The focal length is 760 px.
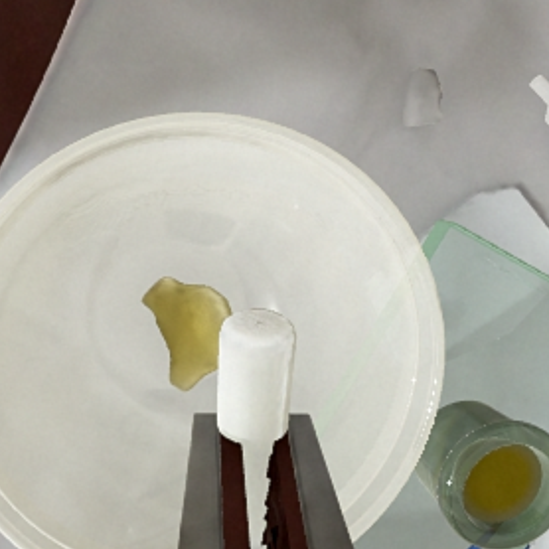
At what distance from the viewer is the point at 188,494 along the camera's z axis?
0.088 meters

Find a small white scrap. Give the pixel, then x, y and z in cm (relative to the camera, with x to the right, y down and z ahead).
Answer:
(419, 81), at (3.9, -5.2, 21.7)

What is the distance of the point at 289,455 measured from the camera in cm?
9.7

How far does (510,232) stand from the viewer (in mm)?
233

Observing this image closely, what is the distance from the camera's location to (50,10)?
62.3 centimetres

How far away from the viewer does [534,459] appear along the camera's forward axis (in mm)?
210

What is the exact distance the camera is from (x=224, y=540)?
0.082m

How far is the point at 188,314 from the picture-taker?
0.201m

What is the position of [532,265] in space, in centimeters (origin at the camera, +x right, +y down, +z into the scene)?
(7.6, -0.2, 23.6)

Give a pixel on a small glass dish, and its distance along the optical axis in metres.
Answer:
[480,484], 0.208 metres

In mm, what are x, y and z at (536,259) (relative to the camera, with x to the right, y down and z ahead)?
(77, -3, 236)

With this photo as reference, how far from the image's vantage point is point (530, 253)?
236mm
